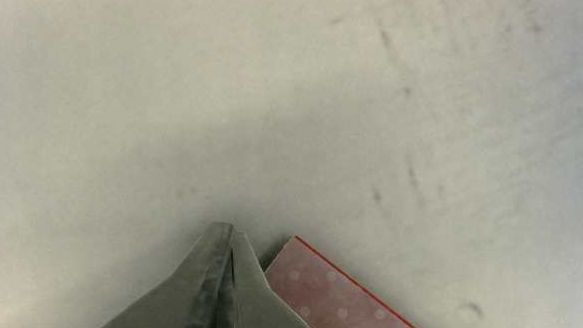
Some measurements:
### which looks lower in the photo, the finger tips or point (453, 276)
point (453, 276)

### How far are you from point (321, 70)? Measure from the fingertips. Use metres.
0.042 metres

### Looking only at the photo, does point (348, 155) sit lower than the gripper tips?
no

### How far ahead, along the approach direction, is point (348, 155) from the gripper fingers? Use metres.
0.017 metres

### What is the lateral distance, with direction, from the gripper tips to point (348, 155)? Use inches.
1.1 inches right

